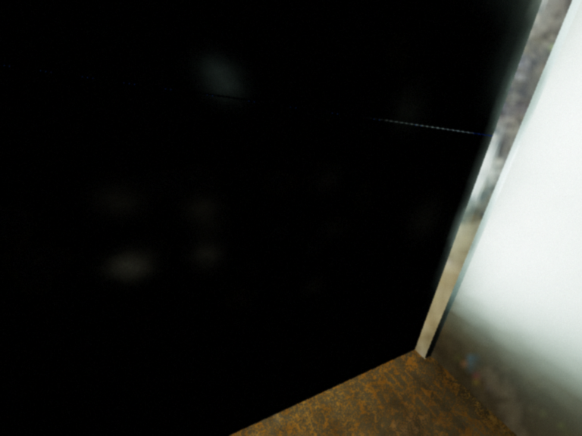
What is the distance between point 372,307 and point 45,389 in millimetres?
1294

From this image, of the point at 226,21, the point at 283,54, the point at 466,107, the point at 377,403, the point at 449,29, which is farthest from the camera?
the point at 377,403

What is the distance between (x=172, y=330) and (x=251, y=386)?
1.739 ft

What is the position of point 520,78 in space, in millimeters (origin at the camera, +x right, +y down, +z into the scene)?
(1049, -638, 958)

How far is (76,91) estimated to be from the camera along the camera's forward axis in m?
0.446

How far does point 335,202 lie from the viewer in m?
0.814

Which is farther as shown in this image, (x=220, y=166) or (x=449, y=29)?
(x=449, y=29)

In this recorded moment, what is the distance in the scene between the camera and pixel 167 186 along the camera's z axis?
0.572 m

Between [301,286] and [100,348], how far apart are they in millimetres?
690

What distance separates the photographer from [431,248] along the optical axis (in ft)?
3.913

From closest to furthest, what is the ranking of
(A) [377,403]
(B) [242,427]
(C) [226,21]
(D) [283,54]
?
(C) [226,21], (D) [283,54], (B) [242,427], (A) [377,403]

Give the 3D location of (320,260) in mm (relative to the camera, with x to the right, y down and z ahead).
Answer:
(127, 181, 888)

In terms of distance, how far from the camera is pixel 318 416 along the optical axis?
44.77 inches

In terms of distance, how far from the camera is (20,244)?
49.3 centimetres

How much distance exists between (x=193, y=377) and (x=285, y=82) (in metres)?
1.107

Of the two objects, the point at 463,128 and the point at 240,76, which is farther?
the point at 463,128

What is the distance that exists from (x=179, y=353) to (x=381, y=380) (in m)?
1.258

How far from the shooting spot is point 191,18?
0.478 m

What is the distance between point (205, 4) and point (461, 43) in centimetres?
91.3

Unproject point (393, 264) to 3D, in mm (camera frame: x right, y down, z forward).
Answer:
(538, 244, 1101)

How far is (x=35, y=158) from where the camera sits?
1.493 ft

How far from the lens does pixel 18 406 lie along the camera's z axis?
2.004 ft

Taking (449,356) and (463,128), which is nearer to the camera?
(463,128)
